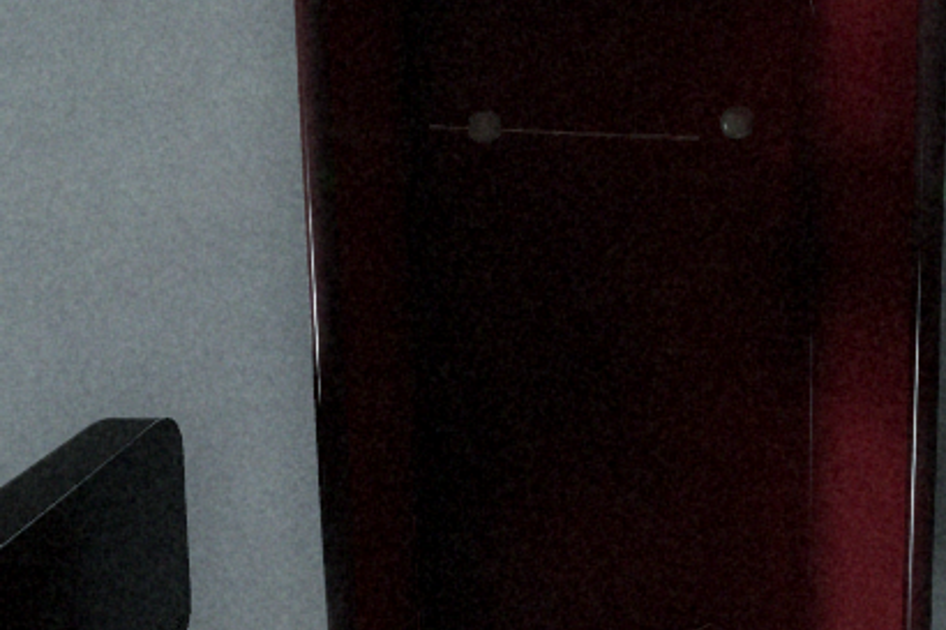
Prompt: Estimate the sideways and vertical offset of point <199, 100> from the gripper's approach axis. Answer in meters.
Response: left 0.055 meters; up 0.037 meters

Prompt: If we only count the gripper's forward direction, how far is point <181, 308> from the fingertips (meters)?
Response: around 0.022 meters

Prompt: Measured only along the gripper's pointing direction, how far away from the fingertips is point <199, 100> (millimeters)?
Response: around 22 millimeters

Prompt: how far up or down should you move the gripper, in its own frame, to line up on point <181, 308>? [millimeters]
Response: up 10 millimeters

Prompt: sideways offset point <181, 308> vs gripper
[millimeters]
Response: left 59 millimeters

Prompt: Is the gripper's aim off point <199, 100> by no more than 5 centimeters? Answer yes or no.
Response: no

